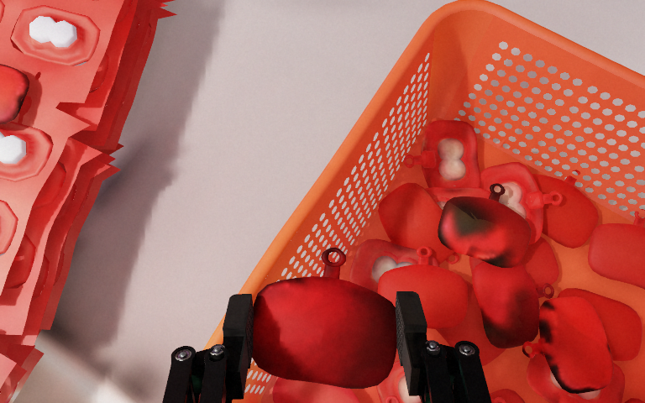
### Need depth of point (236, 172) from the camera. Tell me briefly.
33.0 cm from the camera.

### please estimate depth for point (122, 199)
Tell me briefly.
Estimated at 32.6 cm.

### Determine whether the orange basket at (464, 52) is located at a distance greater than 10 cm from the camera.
yes

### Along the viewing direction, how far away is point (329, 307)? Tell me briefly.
Somewhere near 17.5 cm.

